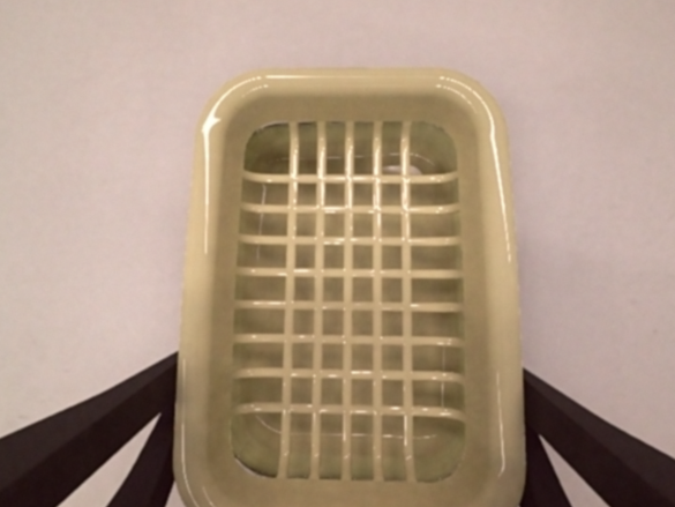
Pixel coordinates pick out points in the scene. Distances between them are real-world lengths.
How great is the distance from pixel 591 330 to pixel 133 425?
0.484ft

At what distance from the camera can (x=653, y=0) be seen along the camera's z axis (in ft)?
0.461

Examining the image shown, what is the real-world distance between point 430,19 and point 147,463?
184mm

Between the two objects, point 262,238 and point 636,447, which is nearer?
point 636,447

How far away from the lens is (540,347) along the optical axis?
0.434 ft

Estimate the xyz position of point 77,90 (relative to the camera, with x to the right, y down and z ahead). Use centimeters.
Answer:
(-11.9, -7.5, 16.1)

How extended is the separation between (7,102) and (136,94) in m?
0.064

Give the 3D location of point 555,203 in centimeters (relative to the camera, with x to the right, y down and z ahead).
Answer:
(8.4, -1.9, 13.7)

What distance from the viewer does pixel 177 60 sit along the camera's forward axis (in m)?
0.157

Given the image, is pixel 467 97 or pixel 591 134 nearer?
pixel 467 97

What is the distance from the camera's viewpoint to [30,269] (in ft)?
0.507

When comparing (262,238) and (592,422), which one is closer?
(592,422)

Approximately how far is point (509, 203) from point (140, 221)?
0.467 feet

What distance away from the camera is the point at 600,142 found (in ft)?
0.450

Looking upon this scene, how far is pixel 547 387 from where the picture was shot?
0.277 feet

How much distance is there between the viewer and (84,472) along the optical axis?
2.45 inches

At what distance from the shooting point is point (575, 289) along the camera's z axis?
133mm
